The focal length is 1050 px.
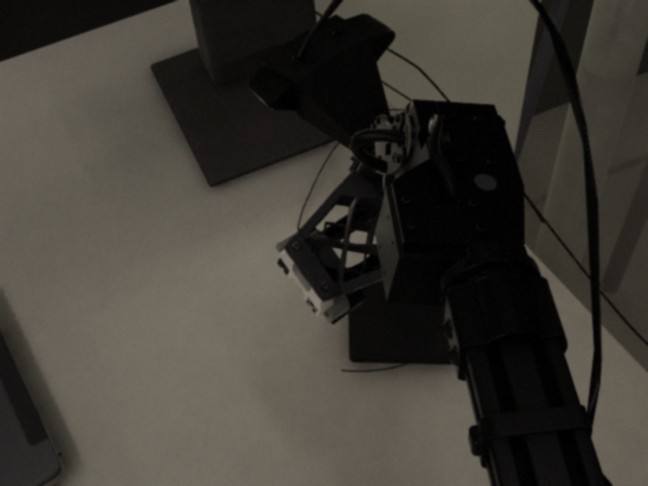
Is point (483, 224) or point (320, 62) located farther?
point (320, 62)

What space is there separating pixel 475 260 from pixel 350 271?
7.18 inches

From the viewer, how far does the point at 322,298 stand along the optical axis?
2.028 feet

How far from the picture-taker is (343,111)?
60.9cm

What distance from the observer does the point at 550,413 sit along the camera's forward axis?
1.347 feet

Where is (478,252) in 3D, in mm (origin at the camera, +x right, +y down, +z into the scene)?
(67, 4, 457)

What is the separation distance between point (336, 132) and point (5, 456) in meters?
0.304

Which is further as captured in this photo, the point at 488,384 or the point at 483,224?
the point at 483,224

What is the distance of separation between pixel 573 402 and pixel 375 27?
0.296 metres

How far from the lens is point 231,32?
76.4 cm

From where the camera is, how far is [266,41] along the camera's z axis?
0.786 meters

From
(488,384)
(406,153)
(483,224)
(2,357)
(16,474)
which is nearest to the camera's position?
(488,384)

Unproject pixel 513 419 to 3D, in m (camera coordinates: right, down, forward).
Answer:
(0.074, 0.069, 0.410)

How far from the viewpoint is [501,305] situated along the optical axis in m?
0.442

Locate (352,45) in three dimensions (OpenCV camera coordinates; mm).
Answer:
(17, -115, 612)

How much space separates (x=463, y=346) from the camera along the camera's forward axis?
435mm

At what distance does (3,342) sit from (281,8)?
12.19 inches

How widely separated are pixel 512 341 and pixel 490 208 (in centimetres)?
7.2

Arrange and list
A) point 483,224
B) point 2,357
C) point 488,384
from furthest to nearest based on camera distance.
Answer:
1. point 2,357
2. point 483,224
3. point 488,384

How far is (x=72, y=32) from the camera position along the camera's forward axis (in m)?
0.695

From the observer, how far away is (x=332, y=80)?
0.607m

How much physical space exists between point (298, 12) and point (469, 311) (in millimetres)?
394
